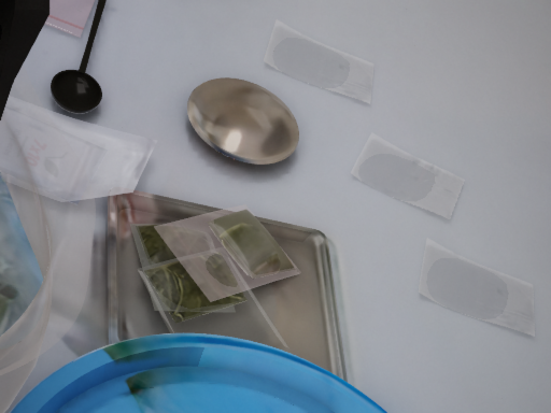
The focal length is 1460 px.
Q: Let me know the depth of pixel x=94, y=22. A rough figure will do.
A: about 114 cm
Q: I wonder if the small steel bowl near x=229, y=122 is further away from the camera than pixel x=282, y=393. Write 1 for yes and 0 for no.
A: 1
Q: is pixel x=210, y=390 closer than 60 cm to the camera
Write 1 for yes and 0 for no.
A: 0
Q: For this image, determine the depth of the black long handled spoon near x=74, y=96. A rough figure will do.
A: about 109 cm
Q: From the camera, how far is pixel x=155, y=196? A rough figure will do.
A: about 103 cm
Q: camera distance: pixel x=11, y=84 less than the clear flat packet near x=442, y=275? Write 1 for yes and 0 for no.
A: 1
